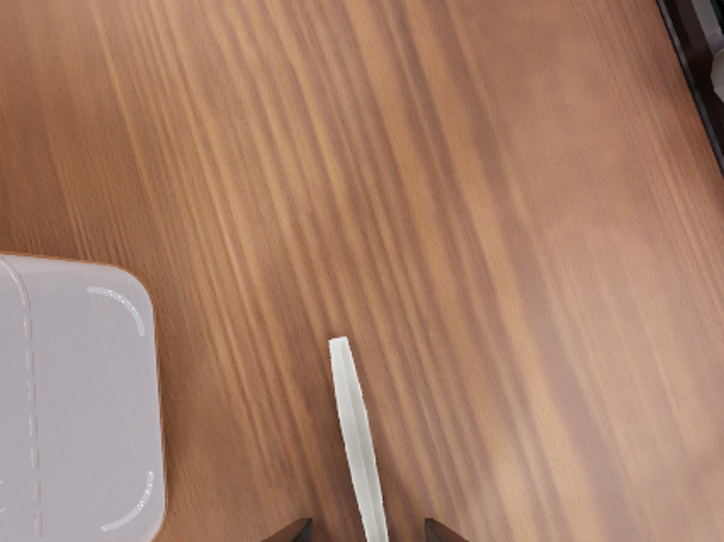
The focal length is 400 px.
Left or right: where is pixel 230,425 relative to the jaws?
The answer is left.
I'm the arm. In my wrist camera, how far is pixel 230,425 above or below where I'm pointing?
That's 4.2 cm up, gripper frame.
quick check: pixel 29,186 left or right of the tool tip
Left, I think.
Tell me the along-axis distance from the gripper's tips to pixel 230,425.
About 0.7 cm, forward only.
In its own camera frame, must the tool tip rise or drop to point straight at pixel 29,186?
That's a move up.
